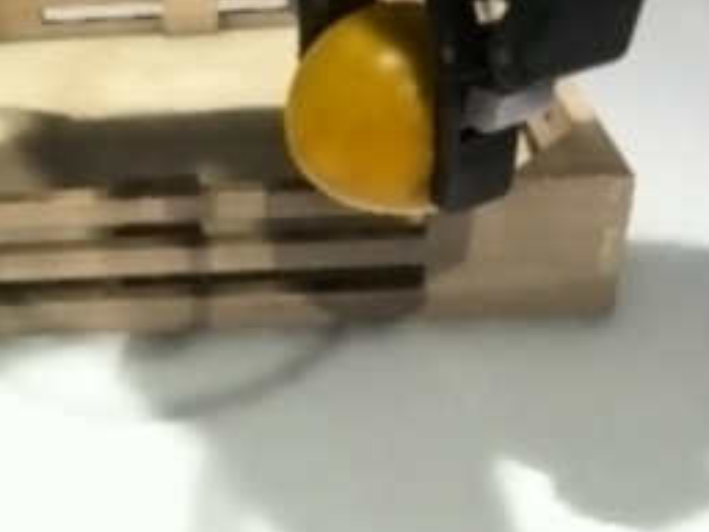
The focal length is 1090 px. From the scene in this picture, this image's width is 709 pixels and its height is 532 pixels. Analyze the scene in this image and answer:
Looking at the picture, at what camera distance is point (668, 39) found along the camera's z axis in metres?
0.593

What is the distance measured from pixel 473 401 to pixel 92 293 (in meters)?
0.131

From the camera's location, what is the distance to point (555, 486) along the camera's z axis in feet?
1.043

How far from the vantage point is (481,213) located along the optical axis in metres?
0.358

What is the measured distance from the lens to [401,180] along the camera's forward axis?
276mm

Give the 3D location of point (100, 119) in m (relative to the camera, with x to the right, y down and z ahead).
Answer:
(-0.121, -0.070, 0.504)

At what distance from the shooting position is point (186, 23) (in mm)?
588

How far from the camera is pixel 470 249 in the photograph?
1.198 feet

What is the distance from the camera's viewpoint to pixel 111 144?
48.3 centimetres

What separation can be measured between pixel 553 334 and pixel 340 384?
2.97 inches

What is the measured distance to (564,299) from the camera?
1.246 ft

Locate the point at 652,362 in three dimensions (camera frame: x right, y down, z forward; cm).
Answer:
(9.3, 3.1, 36.6)

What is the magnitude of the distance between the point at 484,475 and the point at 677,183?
195 millimetres
